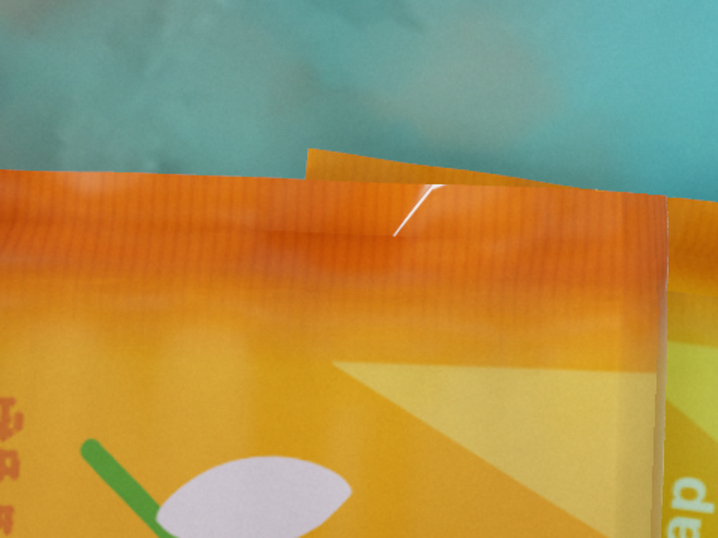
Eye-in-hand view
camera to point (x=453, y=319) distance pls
Around 13.2 cm.
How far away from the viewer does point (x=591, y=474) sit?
Around 13.1 cm.
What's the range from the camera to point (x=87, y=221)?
Around 14.1 cm.
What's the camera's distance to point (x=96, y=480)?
Around 13.1 cm.
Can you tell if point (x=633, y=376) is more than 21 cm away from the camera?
No.
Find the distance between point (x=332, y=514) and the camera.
Around 13.1 cm.
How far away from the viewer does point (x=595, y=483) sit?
Around 13.1 cm.
